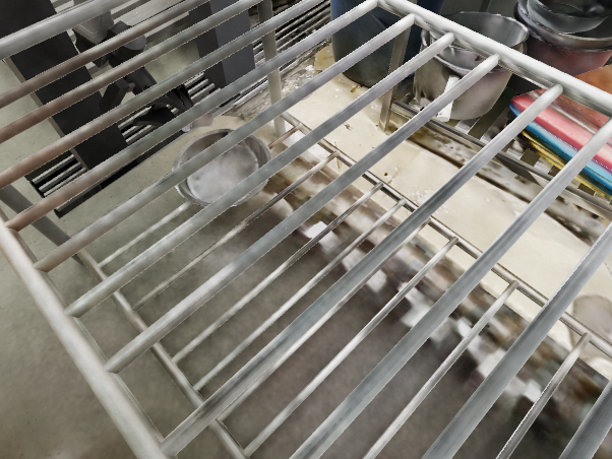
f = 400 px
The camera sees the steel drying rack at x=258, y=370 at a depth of 37.3 cm.
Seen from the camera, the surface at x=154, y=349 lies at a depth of 83.3 cm.
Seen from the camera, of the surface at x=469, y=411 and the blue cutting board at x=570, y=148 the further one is the blue cutting board at x=570, y=148.
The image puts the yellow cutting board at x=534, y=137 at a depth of 102.2 cm.
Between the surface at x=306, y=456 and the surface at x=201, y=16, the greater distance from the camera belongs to the surface at x=201, y=16.
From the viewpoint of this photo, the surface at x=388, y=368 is 36.9 cm away.
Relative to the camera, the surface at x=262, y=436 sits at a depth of 74.9 cm.
